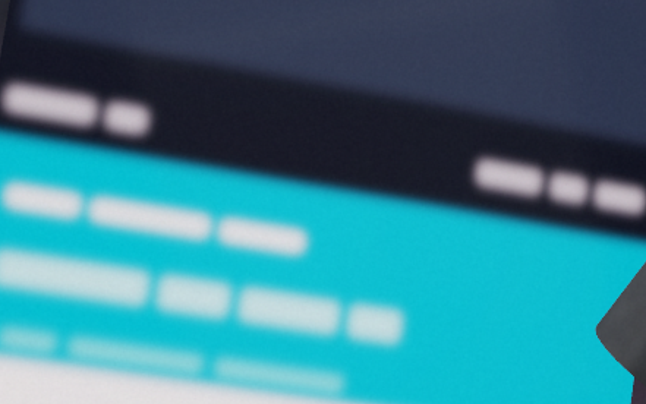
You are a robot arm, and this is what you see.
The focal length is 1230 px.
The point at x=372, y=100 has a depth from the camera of 12.5 cm.
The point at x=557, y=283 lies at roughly 12.9 cm from the camera.
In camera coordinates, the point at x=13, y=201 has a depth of 11.7 cm.
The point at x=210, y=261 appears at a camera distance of 12.1 cm.
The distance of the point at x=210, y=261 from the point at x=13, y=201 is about 2.0 cm.
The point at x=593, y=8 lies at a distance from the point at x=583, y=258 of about 2.7 cm.
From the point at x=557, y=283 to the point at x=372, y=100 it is 2.7 cm.
